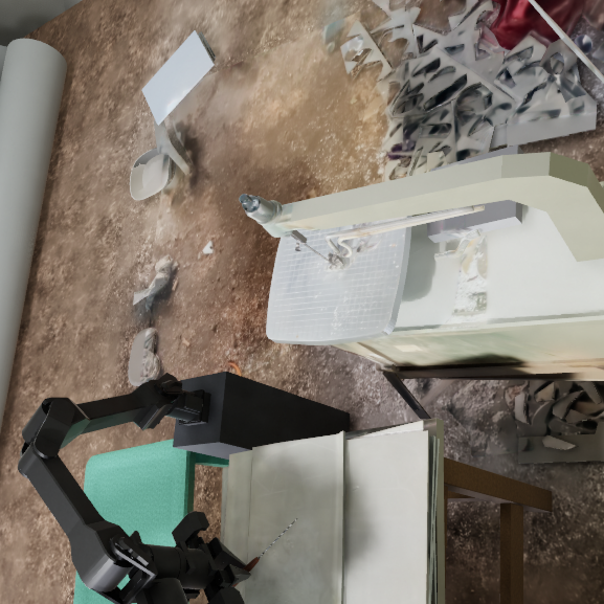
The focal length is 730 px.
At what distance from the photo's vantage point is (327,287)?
1168 millimetres

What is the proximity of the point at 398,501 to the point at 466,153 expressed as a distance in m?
0.972

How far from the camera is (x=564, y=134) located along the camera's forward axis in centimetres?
156.7

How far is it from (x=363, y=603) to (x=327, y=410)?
0.654m

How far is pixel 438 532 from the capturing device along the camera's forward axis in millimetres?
994

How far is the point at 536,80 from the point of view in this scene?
5.461 feet

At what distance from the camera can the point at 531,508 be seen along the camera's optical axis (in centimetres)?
128.2

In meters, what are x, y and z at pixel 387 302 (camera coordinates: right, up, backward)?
(0.128, -0.005, -1.085)

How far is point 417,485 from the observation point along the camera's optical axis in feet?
3.277

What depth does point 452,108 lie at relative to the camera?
5.889 feet

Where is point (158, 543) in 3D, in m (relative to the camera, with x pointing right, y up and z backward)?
(-0.305, -0.520, -1.521)

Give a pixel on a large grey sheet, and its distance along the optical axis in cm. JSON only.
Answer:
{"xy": [389, 535], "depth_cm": 100.1}

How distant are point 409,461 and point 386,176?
1.001 metres

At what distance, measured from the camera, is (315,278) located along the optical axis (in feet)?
3.902

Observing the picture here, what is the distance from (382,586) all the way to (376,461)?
0.595 feet
